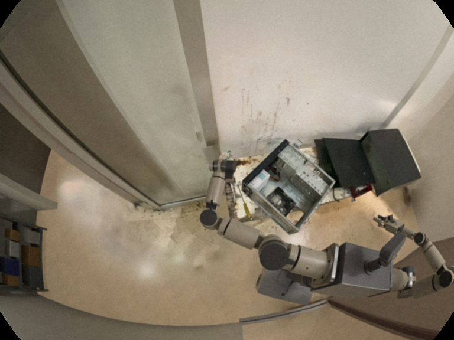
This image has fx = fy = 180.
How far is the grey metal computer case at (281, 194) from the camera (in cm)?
108.8
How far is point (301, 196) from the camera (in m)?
1.114
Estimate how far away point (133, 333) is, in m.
1.100
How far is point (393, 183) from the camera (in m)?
0.913
